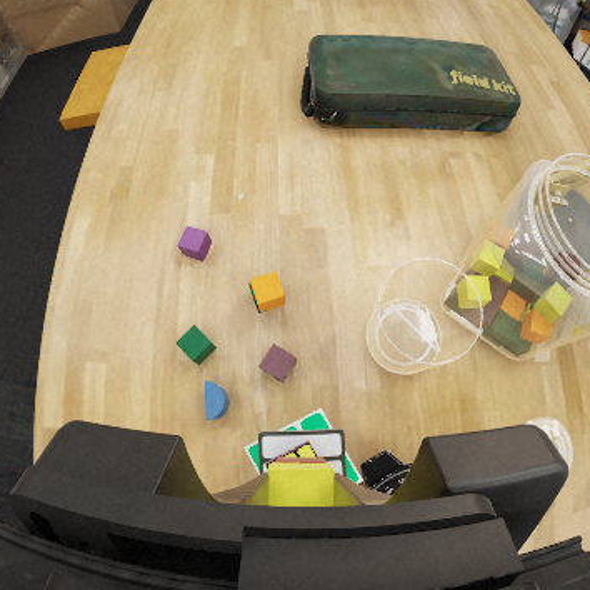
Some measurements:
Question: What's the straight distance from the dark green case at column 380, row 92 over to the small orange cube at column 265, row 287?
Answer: ~0.276 m

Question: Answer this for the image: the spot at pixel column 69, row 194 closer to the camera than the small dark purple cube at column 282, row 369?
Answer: no

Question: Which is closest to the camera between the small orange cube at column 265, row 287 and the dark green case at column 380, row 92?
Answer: The small orange cube is closer.

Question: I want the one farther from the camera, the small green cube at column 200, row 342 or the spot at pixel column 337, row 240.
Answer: That would be the spot at pixel column 337, row 240.

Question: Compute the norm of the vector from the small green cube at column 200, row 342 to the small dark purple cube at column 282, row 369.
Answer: Around 0.081 m.

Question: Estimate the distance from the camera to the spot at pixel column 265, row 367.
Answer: Approximately 0.351 m.

